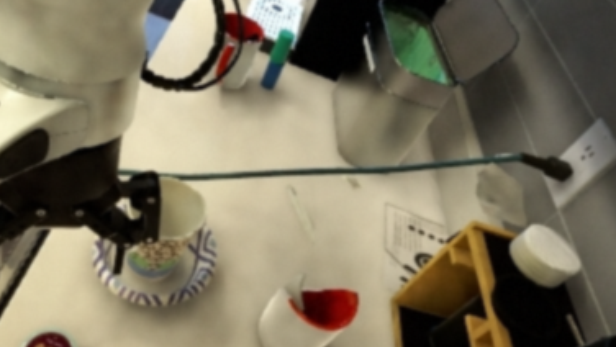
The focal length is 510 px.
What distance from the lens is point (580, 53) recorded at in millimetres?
761

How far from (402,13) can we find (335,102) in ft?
0.69

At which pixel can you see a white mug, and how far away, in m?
[292,341], 0.569 m

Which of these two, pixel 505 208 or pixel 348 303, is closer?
pixel 348 303

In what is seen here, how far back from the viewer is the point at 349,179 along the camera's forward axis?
0.89 metres

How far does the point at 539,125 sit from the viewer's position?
79.8 cm

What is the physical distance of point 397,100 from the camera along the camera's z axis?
81.8 cm

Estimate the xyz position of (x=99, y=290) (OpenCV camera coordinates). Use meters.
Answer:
(-0.242, 0.135, 0.579)

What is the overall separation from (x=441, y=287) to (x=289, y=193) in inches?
10.43

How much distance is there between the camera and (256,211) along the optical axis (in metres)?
0.76

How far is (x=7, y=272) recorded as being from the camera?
606 mm

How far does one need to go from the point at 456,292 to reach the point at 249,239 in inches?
11.52

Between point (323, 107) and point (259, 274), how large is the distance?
0.43 metres

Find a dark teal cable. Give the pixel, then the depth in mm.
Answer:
(412, 167), 674 mm

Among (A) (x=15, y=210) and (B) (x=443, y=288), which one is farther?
(B) (x=443, y=288)

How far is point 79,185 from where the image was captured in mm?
319

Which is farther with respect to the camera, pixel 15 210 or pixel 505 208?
pixel 505 208

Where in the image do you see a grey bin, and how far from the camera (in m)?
[367, 112], 0.855 m

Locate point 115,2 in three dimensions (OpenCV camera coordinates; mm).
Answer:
(-94, -84, 242)

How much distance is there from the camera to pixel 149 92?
840 mm
